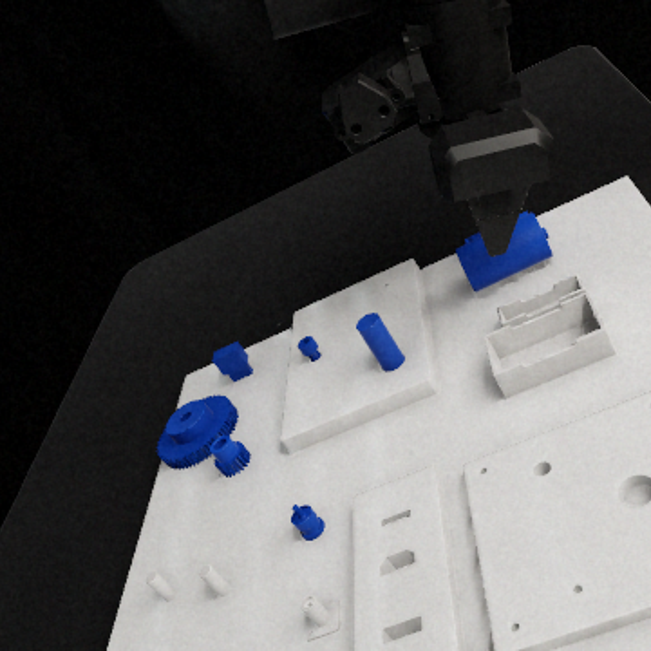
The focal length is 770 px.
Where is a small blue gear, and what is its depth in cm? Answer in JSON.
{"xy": [226, 449], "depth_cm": 49.4}
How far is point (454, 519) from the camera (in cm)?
38.7
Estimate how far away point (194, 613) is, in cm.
42.1
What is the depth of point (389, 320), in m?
0.531
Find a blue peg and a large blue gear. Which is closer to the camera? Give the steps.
Blue peg: pixel (367, 328), depth ≈ 46.7 cm
Large blue gear: pixel (210, 424), depth ≈ 54.3 cm
Comparison: 46.7 < 54.3
Closer: blue peg
